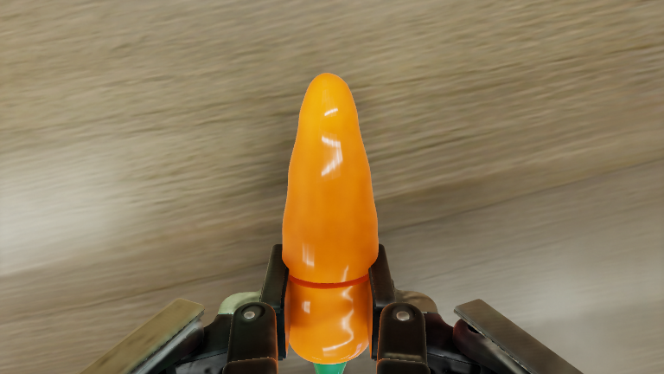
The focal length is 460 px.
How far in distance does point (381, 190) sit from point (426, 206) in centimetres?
2.3

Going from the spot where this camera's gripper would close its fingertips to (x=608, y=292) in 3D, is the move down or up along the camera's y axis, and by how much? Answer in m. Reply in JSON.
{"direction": "down", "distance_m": 0.025}

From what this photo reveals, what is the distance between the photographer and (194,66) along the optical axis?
0.627 ft

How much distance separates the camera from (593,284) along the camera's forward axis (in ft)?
0.76

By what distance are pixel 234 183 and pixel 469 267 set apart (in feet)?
0.39

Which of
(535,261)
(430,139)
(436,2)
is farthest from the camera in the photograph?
(535,261)

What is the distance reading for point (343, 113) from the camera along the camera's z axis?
0.443 feet

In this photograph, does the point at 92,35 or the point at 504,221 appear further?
the point at 504,221

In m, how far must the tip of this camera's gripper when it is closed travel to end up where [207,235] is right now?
0.08

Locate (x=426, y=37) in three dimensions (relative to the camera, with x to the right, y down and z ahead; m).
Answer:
(0.038, -0.060, 0.187)

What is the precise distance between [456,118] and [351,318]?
98mm

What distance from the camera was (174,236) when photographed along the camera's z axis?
0.22 metres

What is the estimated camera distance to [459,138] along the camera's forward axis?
0.20 meters

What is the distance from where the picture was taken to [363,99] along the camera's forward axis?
19.6cm

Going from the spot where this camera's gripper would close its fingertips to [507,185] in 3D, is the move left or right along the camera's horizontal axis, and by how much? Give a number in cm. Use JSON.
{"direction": "right", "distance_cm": 8.1}

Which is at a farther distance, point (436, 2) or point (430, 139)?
point (430, 139)

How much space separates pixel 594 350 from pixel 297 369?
6.23 inches

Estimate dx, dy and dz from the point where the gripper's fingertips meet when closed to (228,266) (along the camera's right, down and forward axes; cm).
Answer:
(-5.0, 1.1, 5.6)

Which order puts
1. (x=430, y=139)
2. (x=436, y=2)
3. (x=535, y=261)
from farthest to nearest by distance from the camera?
(x=535, y=261) > (x=430, y=139) > (x=436, y=2)

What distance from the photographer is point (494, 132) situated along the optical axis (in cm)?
20.2

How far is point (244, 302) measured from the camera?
0.455 feet

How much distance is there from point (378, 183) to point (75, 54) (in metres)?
0.14

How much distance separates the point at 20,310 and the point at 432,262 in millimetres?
210

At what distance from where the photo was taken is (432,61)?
0.625 ft

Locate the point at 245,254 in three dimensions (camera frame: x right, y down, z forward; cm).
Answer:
(-4.2, 3.3, 22.5)

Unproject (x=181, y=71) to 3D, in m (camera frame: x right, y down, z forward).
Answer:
(-0.062, -0.048, 0.192)
